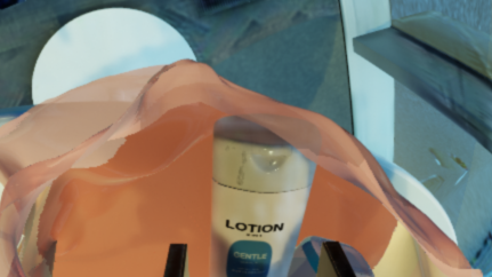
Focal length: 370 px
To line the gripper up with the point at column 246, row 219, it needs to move 0.3 cm left.
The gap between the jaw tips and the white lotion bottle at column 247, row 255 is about 2.4 cm.
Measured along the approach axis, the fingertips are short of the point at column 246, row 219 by 1.4 cm.
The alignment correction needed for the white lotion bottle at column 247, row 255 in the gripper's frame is 0.1 cm left and 1.3 cm down.
